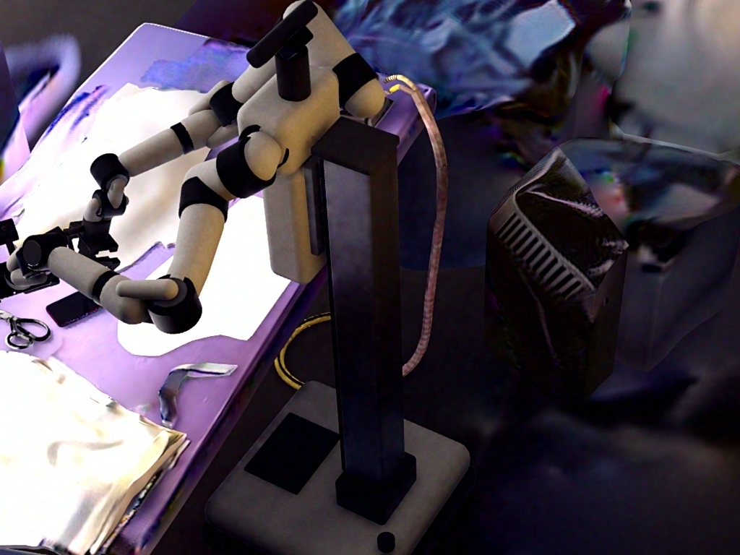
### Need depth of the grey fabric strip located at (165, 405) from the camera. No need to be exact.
Around 2.8 meters

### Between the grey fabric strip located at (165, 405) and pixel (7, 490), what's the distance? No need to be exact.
Around 0.3 meters

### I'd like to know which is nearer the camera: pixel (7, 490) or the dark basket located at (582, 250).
Pixel (7, 490)

